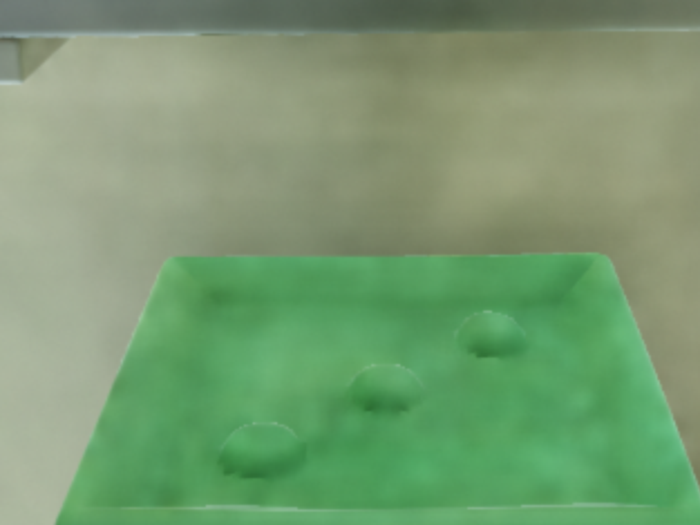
Point (x=611, y=106) has a depth from the camera of 170 millimetres.
The estimated depth of point (x=439, y=258) from the camera is 149 millimetres.
Point (x=611, y=106) lies at a distance from point (x=341, y=345) of about 58 millimetres.
